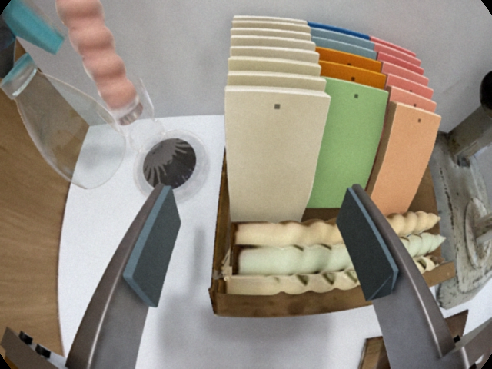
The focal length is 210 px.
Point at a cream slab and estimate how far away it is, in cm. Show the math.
Location: (271, 167)
Edges: (226, 154), (318, 154)
Apparent size = 318 - 226 = 92 px
True size ≈ 4.9 cm
Depth = focal length · true size / apparent size = 210 · 4.9 / 92 = 11.2 cm
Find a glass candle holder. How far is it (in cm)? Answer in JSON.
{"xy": [181, 172], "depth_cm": 16.7}
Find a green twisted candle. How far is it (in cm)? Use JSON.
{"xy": [274, 260], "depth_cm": 11.2}
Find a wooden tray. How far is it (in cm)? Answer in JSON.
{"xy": [283, 305], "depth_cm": 11.3}
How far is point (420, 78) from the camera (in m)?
0.100
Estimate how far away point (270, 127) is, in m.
0.097
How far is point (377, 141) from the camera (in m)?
0.116
